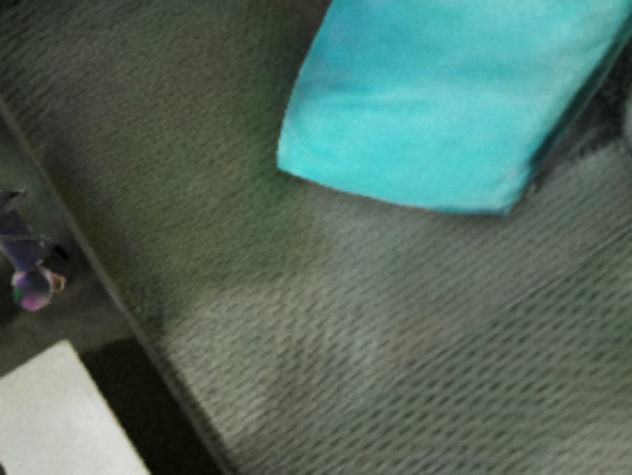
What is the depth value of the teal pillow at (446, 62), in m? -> Estimated at 1.6 meters.
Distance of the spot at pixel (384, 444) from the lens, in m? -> Looks like 1.7 meters.
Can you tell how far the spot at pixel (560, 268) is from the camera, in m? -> I'd say 1.8 meters.
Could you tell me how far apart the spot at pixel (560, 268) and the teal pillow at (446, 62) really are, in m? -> About 0.3 meters, straight-line.
